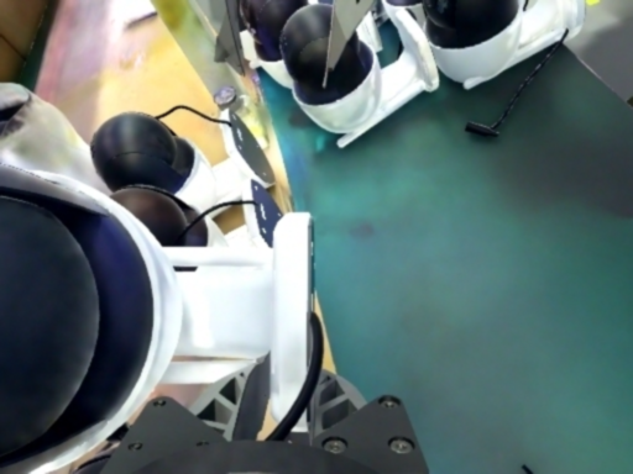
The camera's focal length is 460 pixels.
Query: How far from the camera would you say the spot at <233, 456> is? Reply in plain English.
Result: I'd estimate 7.1 cm.
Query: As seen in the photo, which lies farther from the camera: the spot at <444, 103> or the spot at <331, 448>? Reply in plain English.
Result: The spot at <444, 103> is further.
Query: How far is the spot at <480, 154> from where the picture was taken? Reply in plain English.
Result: Its depth is about 51.3 cm.
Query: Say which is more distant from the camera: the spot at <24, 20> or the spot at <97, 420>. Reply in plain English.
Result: The farther one is the spot at <24, 20>.
